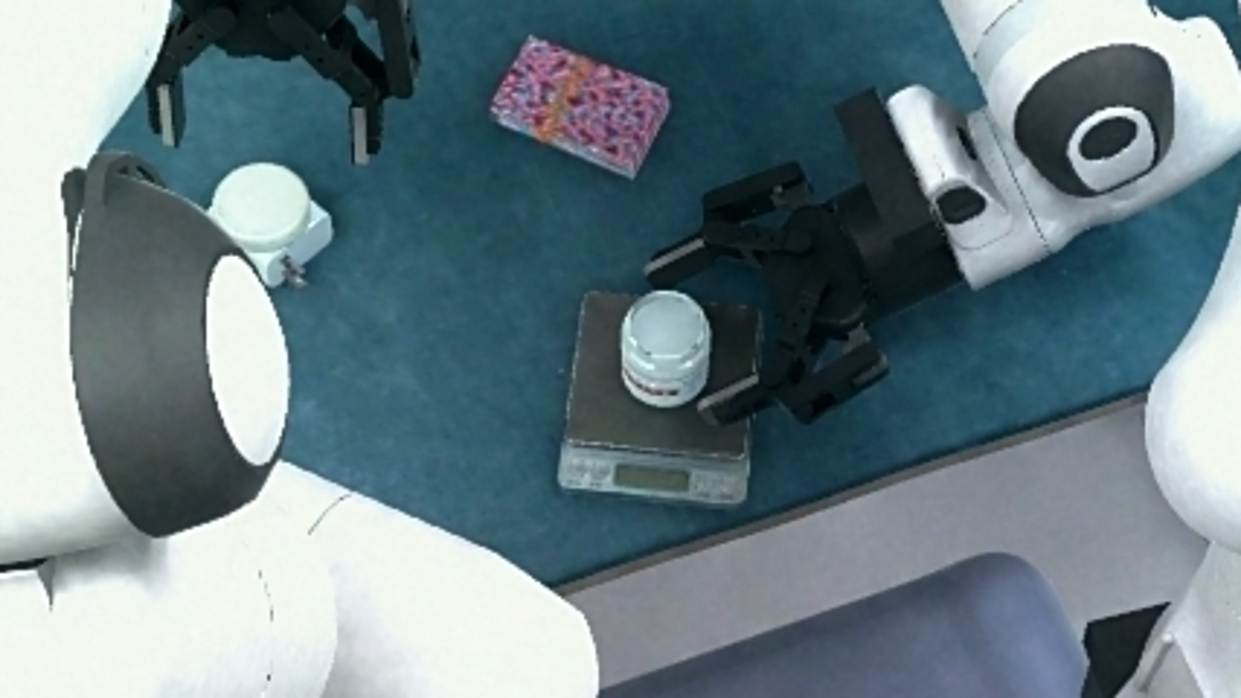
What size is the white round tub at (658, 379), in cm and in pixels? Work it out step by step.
Physical size: about 6.4 cm
Opposite edges: (665, 290), (665, 406)
Size in the image = 406 - 290 = 116 px
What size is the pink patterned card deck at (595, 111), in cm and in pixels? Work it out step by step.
Physical size: about 9.6 cm
Opposite edges: (506, 76), (656, 136)
Size in the image = sqrt((656 - 506)^2 + (136 - 76)^2) = 162 px
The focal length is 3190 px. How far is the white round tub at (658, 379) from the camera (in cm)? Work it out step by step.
Distance = focal length * physical size / size in the image = 3190 * 6.4 / 116 = 176.0 cm
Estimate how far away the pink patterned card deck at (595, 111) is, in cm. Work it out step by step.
Distance = focal length * physical size / size in the image = 3190 * 9.6 / 162 = 189.0 cm
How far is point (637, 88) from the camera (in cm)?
188.4
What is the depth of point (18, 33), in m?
1.011
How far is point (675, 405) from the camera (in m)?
1.787
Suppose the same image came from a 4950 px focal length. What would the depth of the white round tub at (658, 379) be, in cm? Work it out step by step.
Distance = focal length * physical size / size in the image = 4950 * 6.4 / 116 = 273.1 cm
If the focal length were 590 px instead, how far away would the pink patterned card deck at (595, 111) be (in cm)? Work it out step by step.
Distance = focal length * physical size / size in the image = 590 * 9.6 / 162 = 35.0 cm
